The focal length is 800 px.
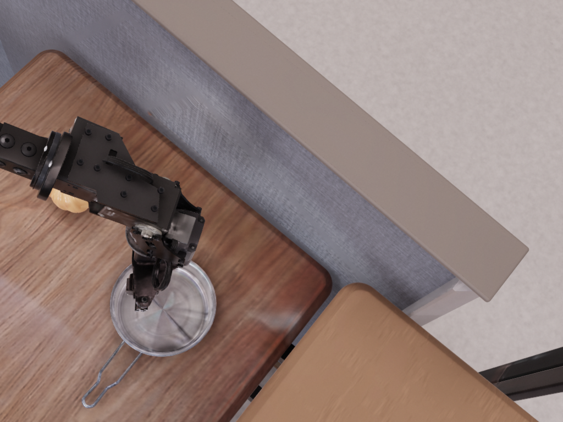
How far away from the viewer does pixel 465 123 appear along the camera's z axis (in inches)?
63.27

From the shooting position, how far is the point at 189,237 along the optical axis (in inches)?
23.81

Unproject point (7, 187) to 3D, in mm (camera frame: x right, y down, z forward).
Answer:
(-274, -24, 801)

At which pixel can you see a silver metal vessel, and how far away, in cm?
[187,294], 79.2 cm

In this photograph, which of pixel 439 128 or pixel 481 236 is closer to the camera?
pixel 481 236

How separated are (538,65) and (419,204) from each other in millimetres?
1181

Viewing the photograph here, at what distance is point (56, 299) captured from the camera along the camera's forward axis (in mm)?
774

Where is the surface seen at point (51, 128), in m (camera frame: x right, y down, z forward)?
(-0.237, -0.085, 0.825)

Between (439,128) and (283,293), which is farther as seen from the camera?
(439,128)

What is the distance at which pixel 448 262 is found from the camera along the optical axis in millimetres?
603

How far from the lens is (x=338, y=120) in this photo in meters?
0.627

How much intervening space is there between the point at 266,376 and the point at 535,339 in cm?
50.8

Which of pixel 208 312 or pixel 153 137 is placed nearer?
pixel 208 312

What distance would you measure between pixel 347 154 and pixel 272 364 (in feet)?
0.876

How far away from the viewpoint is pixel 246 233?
2.689 feet

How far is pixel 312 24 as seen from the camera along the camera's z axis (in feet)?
5.345

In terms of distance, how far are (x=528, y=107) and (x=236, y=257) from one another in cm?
102.6

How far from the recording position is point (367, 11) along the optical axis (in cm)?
165.6
